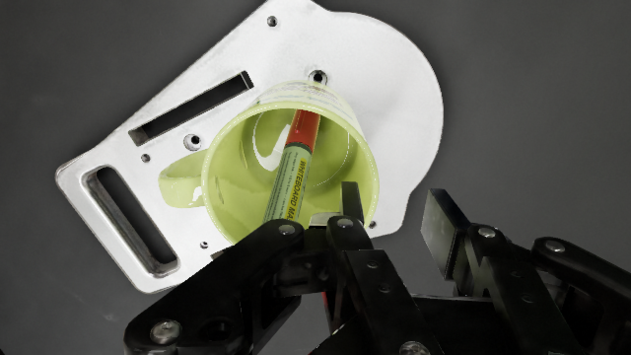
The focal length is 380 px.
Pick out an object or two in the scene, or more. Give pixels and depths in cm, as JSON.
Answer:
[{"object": "marker", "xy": [287, 188], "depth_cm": 20.3}]

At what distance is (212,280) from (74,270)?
318mm

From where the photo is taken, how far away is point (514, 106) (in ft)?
0.93

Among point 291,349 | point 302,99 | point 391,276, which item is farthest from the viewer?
point 291,349

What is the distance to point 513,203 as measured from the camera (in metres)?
0.31

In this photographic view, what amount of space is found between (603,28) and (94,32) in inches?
13.89

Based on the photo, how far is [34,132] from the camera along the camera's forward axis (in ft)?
0.97

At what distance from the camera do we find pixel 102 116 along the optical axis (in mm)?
291

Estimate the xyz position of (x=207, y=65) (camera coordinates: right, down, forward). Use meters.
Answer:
(-0.072, -0.075, 0.257)

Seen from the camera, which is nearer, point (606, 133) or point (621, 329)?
point (621, 329)

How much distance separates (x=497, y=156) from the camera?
0.972 feet

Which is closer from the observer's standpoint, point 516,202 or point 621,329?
point 621,329

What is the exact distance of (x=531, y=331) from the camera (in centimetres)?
7.4

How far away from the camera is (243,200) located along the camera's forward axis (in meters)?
0.23

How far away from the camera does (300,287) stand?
11.8cm

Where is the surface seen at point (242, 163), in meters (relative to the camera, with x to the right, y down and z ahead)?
(-0.049, -0.010, 0.256)

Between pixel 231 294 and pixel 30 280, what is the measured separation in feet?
1.17

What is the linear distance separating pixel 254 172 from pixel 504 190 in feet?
0.65
